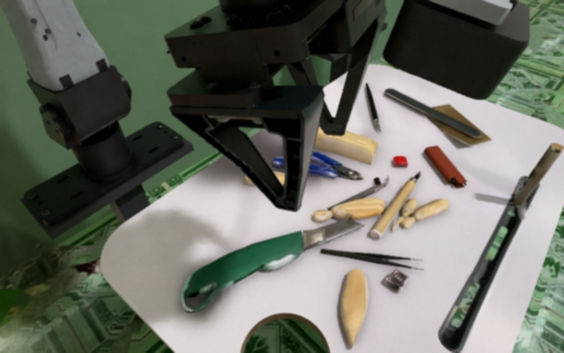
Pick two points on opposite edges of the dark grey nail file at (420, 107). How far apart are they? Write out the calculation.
Real size ≈ 17.0 cm
Opposite edges: (386, 90), (482, 138)
Size in pixels = sqrt((482 - 386)^2 + (138 - 90)^2) = 107 px
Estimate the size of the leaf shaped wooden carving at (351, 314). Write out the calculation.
Real size ≈ 6.8 cm
Opposite edges: (347, 339), (359, 270)
Size in pixels = sqrt((359 - 347)^2 + (339 - 270)^2) = 70 px
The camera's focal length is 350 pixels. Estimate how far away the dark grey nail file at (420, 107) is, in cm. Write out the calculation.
Distance = focal length * real size / size in pixels = 350 * 17.0 / 107 = 55.6 cm
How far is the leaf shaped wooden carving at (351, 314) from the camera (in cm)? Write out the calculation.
Distance = focal length * real size / size in pixels = 350 * 6.8 / 70 = 34.0 cm
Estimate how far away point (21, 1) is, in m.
0.290
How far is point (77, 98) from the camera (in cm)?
34.8
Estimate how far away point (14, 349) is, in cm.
56.0
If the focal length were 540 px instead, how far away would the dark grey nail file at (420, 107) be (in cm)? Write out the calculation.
Distance = focal length * real size / size in pixels = 540 * 17.0 / 107 = 85.8 cm
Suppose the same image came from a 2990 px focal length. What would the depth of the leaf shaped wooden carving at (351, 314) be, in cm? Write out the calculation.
Distance = focal length * real size / size in pixels = 2990 * 6.8 / 70 = 290.5 cm
